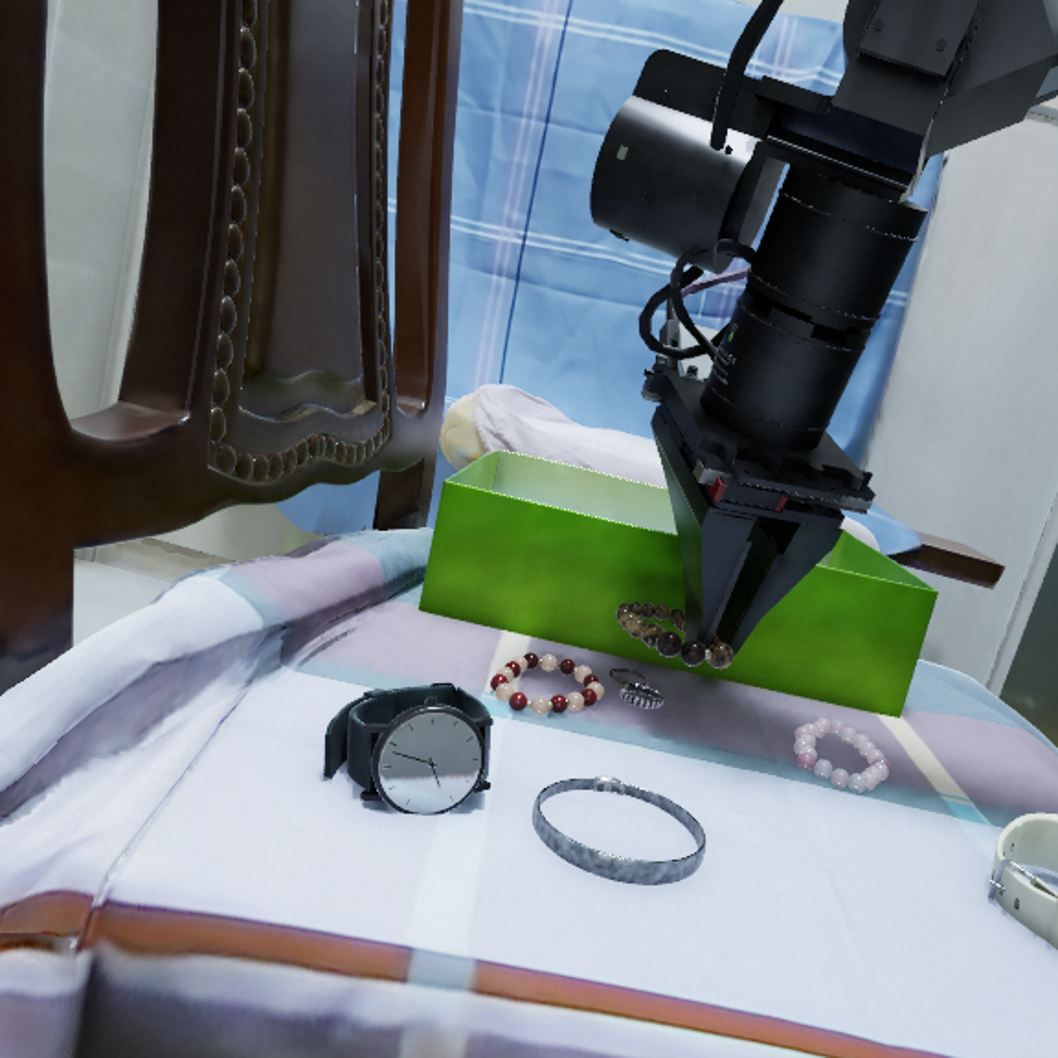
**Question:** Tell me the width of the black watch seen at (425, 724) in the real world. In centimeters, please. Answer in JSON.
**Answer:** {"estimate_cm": 5.3}

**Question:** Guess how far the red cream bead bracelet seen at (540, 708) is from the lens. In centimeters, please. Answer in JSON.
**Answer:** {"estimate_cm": 36.0}

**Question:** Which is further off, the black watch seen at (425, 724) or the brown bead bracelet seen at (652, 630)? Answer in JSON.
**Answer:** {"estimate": "brown bead bracelet"}

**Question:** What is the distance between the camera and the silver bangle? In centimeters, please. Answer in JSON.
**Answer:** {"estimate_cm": 25.6}

